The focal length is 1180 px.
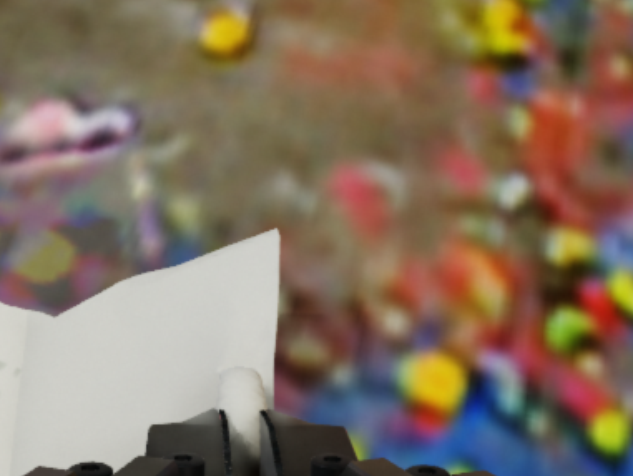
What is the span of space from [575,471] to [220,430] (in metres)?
0.127

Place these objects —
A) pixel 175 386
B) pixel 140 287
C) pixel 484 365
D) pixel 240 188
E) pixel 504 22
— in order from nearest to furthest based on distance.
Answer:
1. pixel 175 386
2. pixel 140 287
3. pixel 484 365
4. pixel 240 188
5. pixel 504 22

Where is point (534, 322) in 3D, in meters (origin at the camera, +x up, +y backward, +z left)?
(-0.022, -0.311, -0.057)

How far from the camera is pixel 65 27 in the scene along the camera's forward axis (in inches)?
13.80

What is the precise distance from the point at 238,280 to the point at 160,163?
77mm

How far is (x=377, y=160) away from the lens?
33.4cm

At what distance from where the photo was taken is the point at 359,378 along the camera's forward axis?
0.298m

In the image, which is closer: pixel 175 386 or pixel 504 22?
pixel 175 386

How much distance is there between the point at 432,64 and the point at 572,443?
0.400 feet

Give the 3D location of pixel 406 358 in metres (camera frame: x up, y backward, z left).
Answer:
(-0.031, -0.302, -0.023)

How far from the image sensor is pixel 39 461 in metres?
0.271

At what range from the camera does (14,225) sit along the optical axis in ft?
1.026

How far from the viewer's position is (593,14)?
37.0cm

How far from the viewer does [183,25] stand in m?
0.354

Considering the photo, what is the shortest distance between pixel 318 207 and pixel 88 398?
8.8 cm

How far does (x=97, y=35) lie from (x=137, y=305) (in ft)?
0.353

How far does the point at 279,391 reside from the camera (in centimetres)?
29.4

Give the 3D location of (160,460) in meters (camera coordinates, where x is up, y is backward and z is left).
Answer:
(-0.029, -0.152, 0.020)

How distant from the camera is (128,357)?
271 millimetres

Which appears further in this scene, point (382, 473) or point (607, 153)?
point (607, 153)

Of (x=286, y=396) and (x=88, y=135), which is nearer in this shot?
(x=286, y=396)

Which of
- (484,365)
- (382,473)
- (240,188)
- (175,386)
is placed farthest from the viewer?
(240,188)

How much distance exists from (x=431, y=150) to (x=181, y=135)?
0.233 feet
